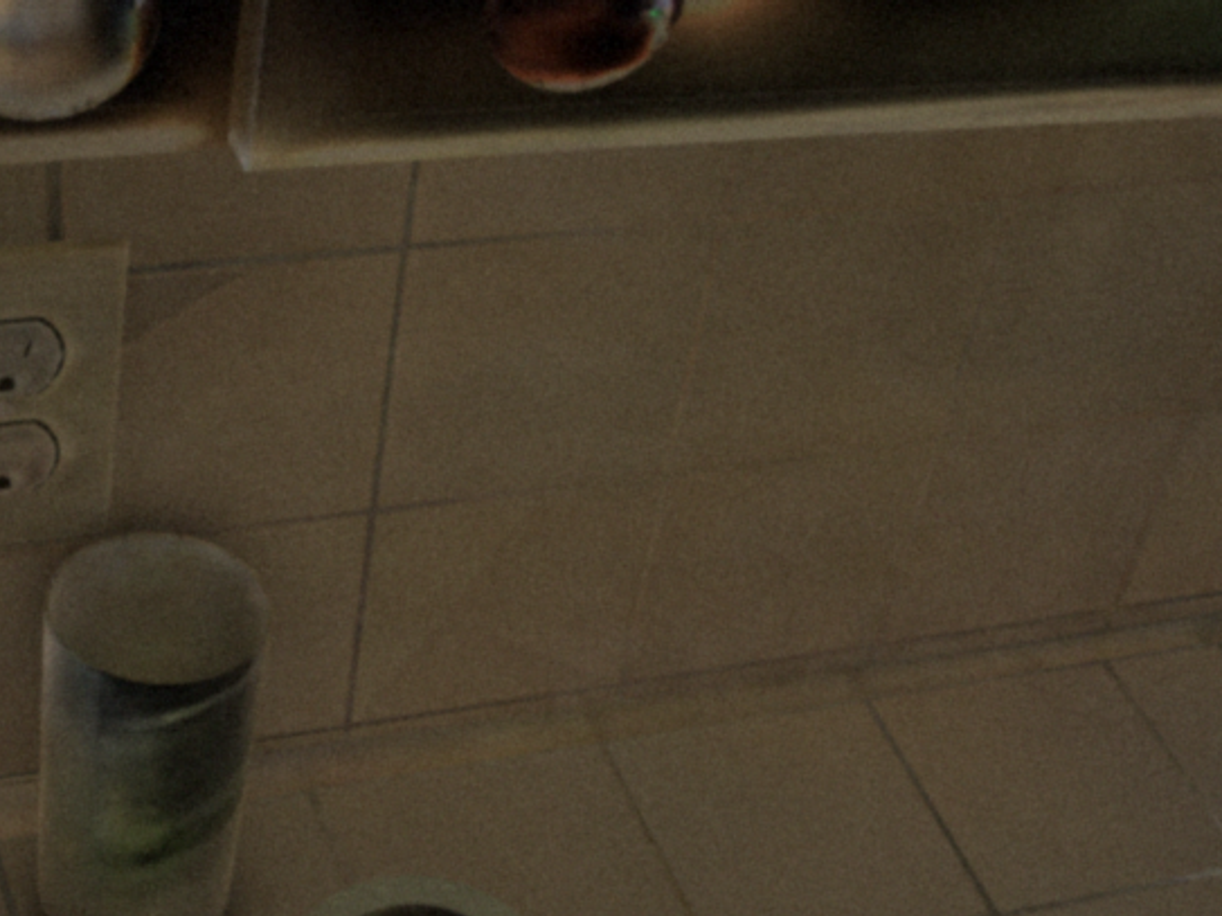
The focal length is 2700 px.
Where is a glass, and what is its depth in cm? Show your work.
Position in the image: (129, 813)
Opposite edges: (40, 742), (251, 747)
Size in the image = √((251 - 40)² + (747 - 742)²) = 211 px
Physical size ≈ 6.6 cm
Depth = focal length · physical size / size in the image = 2700 · 6.6 / 211 = 84.5 cm
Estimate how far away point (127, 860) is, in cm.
86.6
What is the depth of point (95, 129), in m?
0.398
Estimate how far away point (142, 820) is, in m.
0.852
